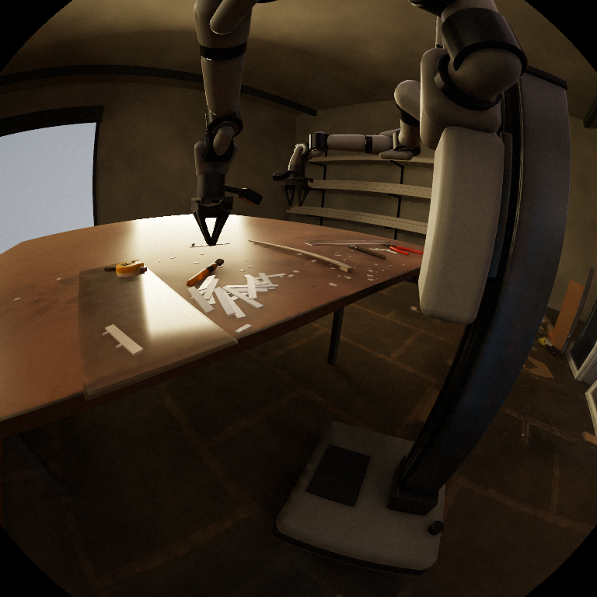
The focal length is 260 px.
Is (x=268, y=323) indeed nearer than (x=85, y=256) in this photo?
Yes

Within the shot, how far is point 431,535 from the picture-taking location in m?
0.421

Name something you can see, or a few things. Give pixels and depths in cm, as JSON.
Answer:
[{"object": "clear sheet", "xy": [153, 303], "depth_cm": 34.0}, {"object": "yellow tape measure", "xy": [122, 268], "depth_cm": 42.6}, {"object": "white plastic molding strip", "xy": [330, 242], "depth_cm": 91.9}]

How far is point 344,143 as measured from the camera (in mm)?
705

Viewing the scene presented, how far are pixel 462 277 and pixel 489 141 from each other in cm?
19.5

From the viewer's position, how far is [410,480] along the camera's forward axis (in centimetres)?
49.4

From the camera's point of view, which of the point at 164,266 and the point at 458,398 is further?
the point at 164,266

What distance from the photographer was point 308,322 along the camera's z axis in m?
0.370

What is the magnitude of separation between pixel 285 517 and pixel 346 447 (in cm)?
32.1

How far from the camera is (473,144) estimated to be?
0.238 m

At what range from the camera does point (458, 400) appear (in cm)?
39.2

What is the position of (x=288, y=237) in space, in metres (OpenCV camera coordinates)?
(-0.042, -0.245, 1.015)

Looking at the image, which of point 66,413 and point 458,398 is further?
point 458,398

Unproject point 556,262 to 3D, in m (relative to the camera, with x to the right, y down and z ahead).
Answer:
(0.397, -0.055, 0.251)

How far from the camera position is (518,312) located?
0.303m

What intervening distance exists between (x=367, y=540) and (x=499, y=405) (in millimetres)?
477

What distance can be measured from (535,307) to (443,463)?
398 mm

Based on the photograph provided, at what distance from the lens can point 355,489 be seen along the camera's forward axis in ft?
1.951
